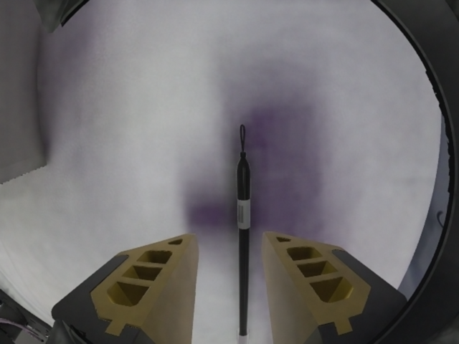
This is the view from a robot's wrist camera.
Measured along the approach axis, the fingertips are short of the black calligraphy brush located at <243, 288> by 1 inch.
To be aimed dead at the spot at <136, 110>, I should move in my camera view up.
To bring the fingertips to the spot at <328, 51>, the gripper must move 3 inches to the right, 4 inches up and 3 inches forward.
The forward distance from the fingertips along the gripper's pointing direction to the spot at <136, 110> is 2 inches.
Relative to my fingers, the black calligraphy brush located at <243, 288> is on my right.
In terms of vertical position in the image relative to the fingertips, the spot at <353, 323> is further down.
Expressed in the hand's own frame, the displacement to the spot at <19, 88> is 6 inches to the left, 4 inches up and 1 inch forward.
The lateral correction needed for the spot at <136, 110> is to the left.
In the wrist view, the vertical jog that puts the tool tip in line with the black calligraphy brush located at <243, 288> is 3 inches down.
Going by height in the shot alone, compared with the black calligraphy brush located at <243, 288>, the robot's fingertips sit higher.
